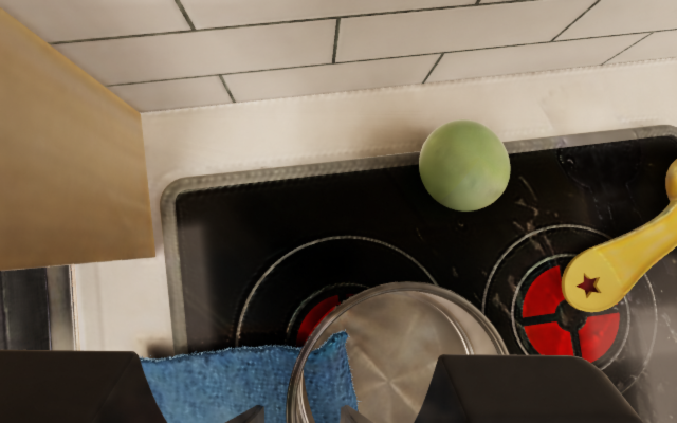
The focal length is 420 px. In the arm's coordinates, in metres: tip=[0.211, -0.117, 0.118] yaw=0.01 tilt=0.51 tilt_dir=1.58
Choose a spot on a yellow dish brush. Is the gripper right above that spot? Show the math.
Yellow dish brush: pixel (627, 268)
Spot straight below the gripper: (305, 377)
Gap right in the picture ≈ 0.158 m
Gap up in the picture ≈ 0.053 m
Picture right, in the arm's axes = (cos(yaw), sin(yaw)) = (cos(0.01), sin(0.01)) = (1.000, 0.010)
Picture up, in the arm's axes = (-sin(yaw), cos(yaw)) = (-0.010, 1.000)
Move = gap right · picture right + gap up · picture up = 0.158 · (1.000, 0.010) + 0.053 · (-0.010, 1.000) = (0.157, 0.055) m
New position = tip + move = (0.211, -0.117) + (0.157, 0.055) = (0.368, -0.062) m
Length of the move = √(0.157² + 0.055²) = 0.166 m
Lined up (within 0.02 m)? 0.166 ≥ 0.02, so no
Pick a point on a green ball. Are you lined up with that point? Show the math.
Green ball: pixel (447, 160)
Spot straight below the gripper: (305, 377)
Gap right in the picture ≈ 0.057 m
Gap up in the picture ≈ 0.097 m
Picture right, in the arm's axes = (cos(yaw), sin(yaw)) = (cos(0.01), sin(0.01)) = (1.000, 0.010)
Picture up, in the arm's axes = (-sin(yaw), cos(yaw)) = (-0.010, 1.000)
Move = gap right · picture right + gap up · picture up = 0.057 · (1.000, 0.010) + 0.097 · (-0.010, 1.000) = (0.056, 0.098) m
New position = tip + move = (0.211, -0.117) + (0.056, 0.098) = (0.267, -0.019) m
Length of the move = √(0.056² + 0.098²) = 0.113 m
Lined up (within 0.02 m)? 0.113 ≥ 0.02, so no
